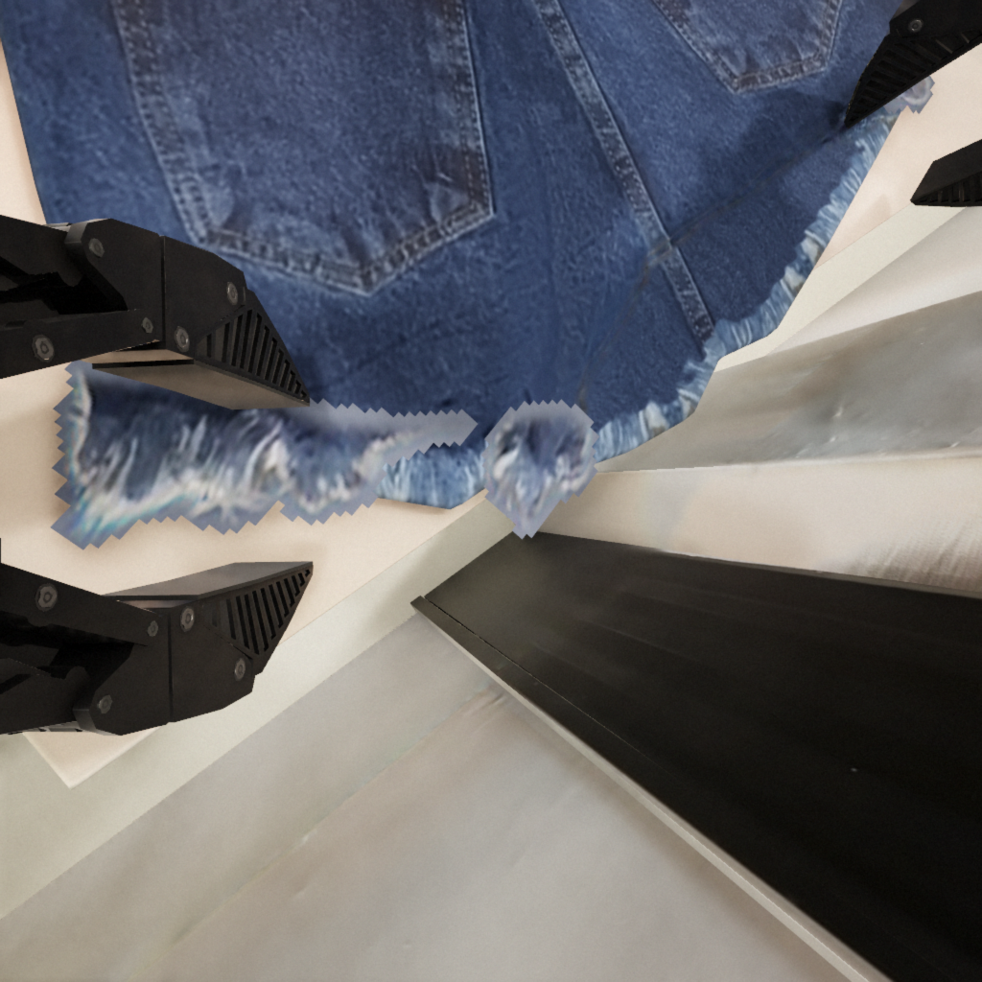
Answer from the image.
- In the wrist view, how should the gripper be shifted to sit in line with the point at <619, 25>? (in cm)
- 12.5 cm right; 20.5 cm up
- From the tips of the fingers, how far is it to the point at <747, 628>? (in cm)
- 37.7 cm
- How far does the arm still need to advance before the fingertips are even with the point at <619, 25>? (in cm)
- 7.2 cm
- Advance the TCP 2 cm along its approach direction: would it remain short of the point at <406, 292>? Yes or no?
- yes
